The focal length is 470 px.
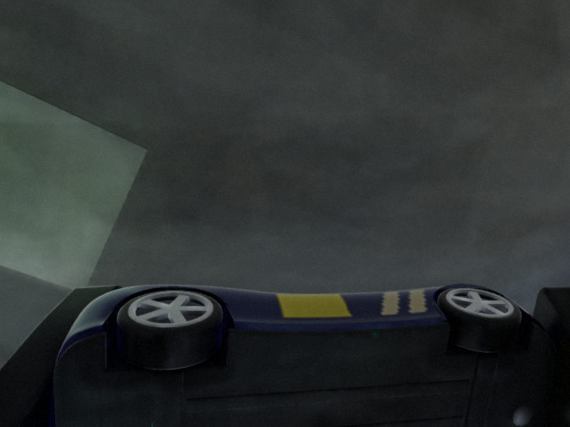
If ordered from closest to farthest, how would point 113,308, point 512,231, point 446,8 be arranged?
1. point 113,308
2. point 446,8
3. point 512,231

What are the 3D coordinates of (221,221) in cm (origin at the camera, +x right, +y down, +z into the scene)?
(-1.4, 0.2, 11.0)

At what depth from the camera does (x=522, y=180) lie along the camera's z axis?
3.84 inches

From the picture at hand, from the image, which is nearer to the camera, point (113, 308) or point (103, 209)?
point (113, 308)

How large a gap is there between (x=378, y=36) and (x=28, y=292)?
106mm

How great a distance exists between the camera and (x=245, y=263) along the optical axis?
0.12 meters

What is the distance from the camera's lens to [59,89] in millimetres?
93

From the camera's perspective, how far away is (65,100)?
0.10 metres

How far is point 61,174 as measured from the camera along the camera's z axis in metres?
0.10

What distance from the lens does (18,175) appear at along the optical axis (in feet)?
0.34

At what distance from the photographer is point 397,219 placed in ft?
0.35

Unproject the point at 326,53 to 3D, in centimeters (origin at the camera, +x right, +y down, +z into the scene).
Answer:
(0.8, -2.9, 8.5)

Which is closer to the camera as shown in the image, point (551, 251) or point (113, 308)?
point (113, 308)

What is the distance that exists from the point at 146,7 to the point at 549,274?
110 mm

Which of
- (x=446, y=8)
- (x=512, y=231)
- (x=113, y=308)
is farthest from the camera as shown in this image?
(x=512, y=231)

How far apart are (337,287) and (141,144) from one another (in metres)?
0.06

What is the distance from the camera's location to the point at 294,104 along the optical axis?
3.59 inches

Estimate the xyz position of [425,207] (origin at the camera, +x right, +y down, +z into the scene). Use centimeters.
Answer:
(3.2, -0.1, 10.4)

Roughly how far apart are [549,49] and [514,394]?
6.1 centimetres

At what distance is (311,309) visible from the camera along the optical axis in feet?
0.20

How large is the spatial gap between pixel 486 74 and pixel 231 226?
0.210 ft

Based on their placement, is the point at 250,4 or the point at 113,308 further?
the point at 250,4
